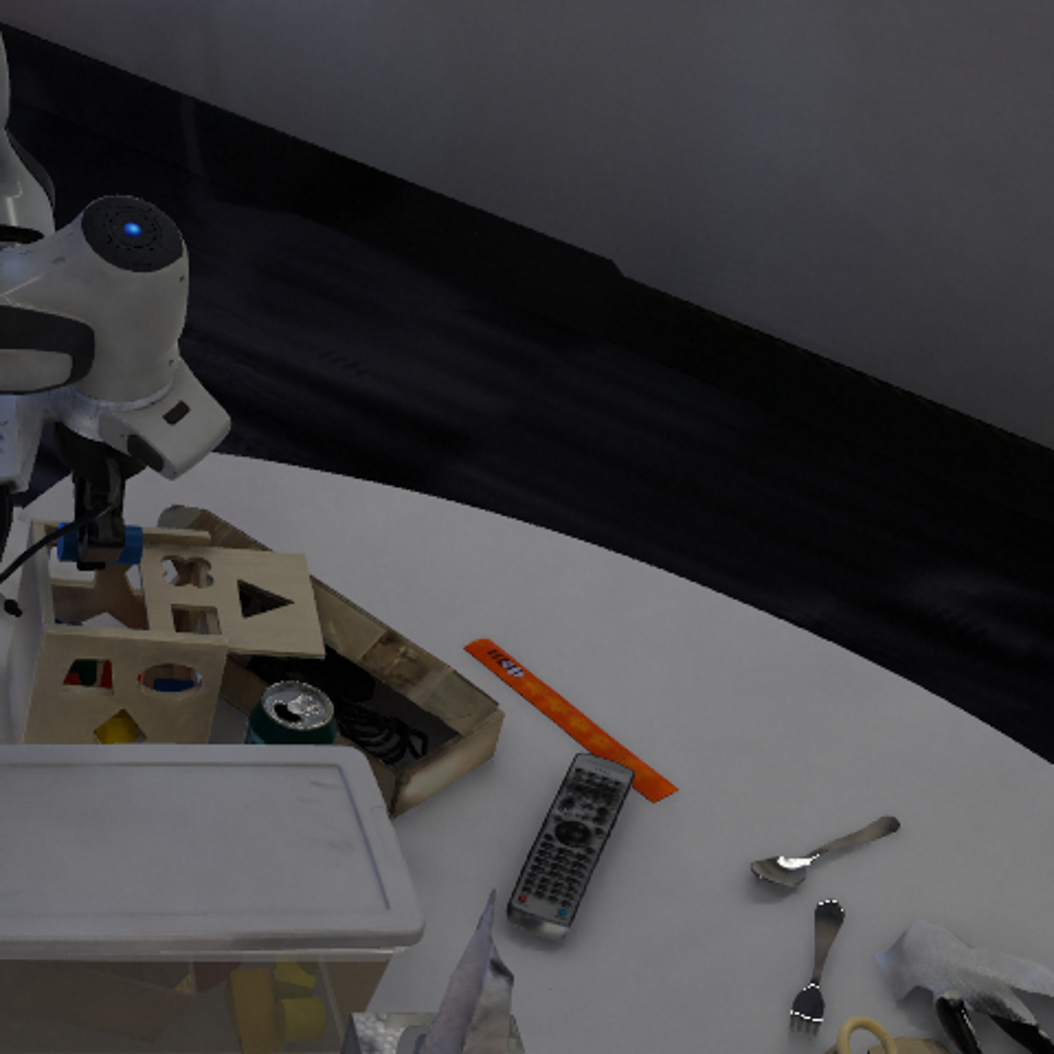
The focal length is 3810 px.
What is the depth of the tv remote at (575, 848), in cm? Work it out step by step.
Real size ≈ 5.0 cm
Edge pixels: (538, 832), (599, 858)
Size in the image = √((599 - 538)² + (858 - 832)²) = 66 px
Depth = focal length · real size / size in the image = 3810 · 5.0 / 66 = 288.6 cm
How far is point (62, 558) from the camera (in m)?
2.814
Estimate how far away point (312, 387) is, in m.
4.730
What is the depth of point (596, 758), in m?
2.947
